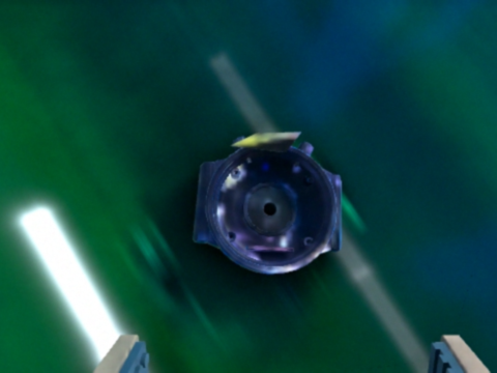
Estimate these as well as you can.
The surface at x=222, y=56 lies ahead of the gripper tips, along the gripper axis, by 7 cm.
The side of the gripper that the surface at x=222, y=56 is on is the left.
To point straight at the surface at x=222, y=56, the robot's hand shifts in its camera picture up.
